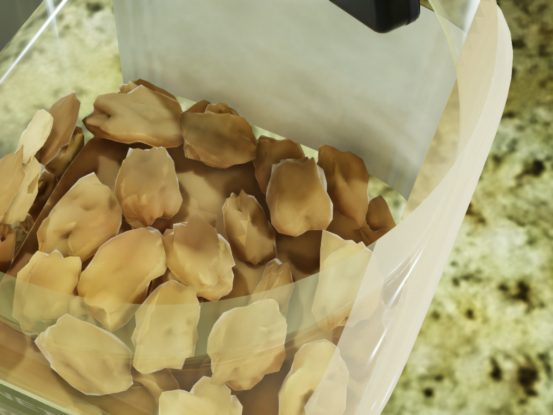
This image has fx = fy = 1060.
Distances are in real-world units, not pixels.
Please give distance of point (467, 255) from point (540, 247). Approximately 0.9 inches.
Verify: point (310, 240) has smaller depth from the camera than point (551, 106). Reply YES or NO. YES
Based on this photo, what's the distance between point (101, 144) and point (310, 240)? That's roughly 2.6 inches.
